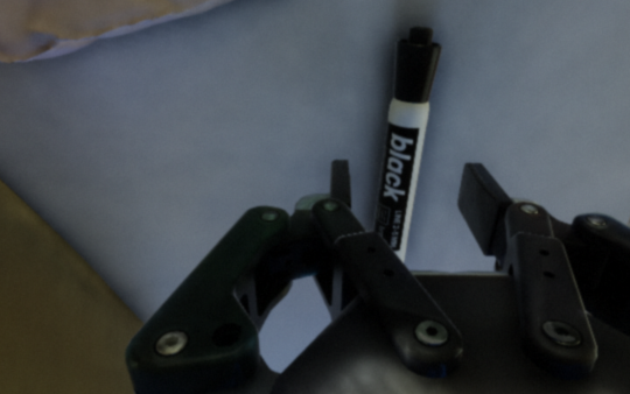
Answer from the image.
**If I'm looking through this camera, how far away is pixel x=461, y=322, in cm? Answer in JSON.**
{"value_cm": 8.4}

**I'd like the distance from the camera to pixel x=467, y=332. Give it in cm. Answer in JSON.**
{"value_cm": 8.1}

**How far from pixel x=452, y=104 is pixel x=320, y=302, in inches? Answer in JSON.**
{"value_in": 5.2}

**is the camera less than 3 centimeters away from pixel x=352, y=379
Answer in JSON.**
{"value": false}

